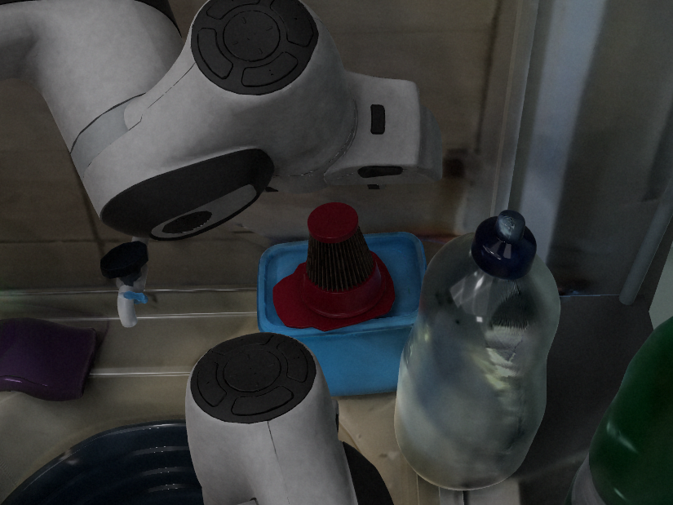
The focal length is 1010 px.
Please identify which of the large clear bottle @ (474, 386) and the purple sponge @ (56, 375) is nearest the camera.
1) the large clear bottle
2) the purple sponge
1
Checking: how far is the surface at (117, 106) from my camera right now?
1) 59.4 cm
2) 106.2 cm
1
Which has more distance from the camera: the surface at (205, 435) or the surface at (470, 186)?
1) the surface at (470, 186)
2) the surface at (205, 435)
1
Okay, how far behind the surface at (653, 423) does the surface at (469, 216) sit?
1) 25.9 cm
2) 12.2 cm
1
